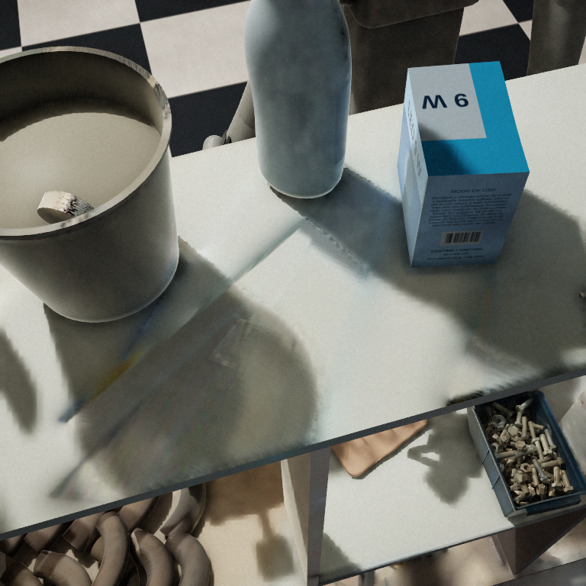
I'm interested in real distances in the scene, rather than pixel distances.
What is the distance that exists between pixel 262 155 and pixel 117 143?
135 millimetres

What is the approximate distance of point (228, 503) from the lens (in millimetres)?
1020

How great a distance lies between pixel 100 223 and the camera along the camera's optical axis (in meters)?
0.417

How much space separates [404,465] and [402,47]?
624mm

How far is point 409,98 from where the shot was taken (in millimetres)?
522

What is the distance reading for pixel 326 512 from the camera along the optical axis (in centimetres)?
100.8

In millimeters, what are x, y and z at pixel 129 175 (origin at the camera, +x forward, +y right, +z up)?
(460, -106, 77)

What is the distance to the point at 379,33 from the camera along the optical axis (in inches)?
40.48

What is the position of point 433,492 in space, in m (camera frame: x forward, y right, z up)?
(1.017, 0.201, -0.287)

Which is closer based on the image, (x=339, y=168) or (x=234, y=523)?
(x=339, y=168)

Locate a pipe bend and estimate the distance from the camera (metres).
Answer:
(197, 497), 1.001 metres

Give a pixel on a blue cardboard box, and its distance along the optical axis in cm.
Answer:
(447, 174), 46.3 cm

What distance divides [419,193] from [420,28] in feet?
2.096

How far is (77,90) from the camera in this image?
1.650ft

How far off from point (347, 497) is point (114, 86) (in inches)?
28.13

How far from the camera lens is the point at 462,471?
3.386 ft

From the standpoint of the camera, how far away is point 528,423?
101.9 cm

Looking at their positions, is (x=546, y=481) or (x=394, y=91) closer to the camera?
(x=546, y=481)

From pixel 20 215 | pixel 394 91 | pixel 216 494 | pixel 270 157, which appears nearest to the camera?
pixel 20 215
